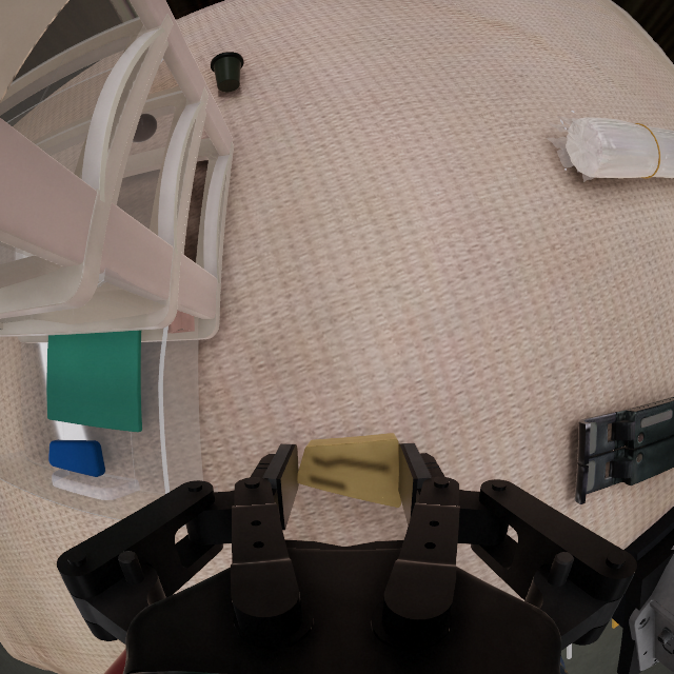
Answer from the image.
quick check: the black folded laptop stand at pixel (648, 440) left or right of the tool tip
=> My answer: right.
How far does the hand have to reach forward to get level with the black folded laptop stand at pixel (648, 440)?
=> 4.9 centimeters.
